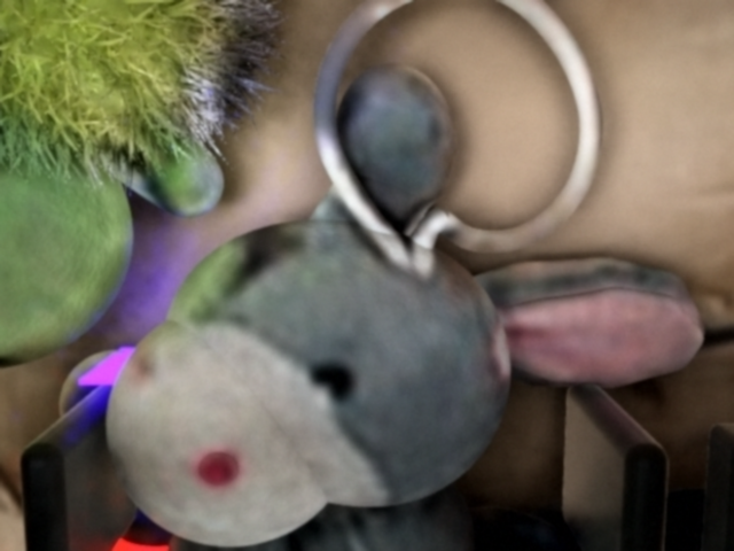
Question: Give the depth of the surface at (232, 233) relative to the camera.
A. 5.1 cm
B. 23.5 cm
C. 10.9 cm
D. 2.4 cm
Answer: C

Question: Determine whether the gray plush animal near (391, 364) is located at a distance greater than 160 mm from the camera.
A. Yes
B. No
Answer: B

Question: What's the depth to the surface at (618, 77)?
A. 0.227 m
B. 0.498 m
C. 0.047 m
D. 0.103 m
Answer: D

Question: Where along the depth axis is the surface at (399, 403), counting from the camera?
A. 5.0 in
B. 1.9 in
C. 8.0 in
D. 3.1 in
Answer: D

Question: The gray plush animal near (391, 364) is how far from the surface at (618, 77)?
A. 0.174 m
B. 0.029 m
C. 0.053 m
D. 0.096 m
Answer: C

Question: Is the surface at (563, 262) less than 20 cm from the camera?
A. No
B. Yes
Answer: B

